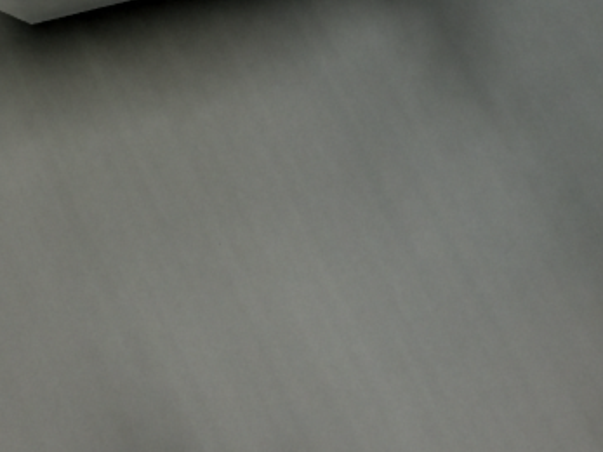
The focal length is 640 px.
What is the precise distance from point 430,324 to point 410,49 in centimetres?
11.1

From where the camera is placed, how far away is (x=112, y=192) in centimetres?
27.7

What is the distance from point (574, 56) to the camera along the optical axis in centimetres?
23.8

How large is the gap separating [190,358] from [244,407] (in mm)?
29

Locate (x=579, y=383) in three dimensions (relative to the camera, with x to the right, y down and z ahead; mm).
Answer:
(108, 60, 244)

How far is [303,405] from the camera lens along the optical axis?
26.5 centimetres

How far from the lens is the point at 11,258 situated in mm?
286

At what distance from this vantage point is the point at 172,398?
27.5 cm

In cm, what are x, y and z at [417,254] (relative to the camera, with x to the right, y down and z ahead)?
(4.8, 1.1, 25.4)

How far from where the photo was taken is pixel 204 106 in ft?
0.880

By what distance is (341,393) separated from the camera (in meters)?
0.262

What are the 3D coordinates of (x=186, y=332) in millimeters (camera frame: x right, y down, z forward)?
(-44, 41, 273)

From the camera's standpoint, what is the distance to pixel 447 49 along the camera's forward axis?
24.8 cm

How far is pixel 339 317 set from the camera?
26.1cm

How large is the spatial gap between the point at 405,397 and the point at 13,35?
223 mm
